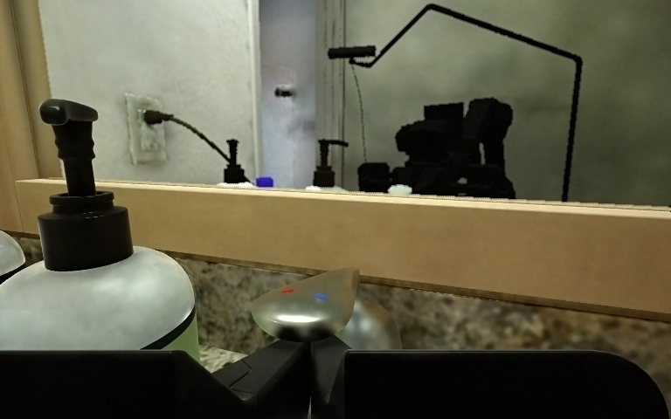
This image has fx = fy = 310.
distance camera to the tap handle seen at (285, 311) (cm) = 7.4
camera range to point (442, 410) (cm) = 2.7
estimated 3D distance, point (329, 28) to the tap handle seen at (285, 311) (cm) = 20.1
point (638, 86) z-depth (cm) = 16.8
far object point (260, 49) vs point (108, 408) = point (260, 49)
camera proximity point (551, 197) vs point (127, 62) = point (551, 197)
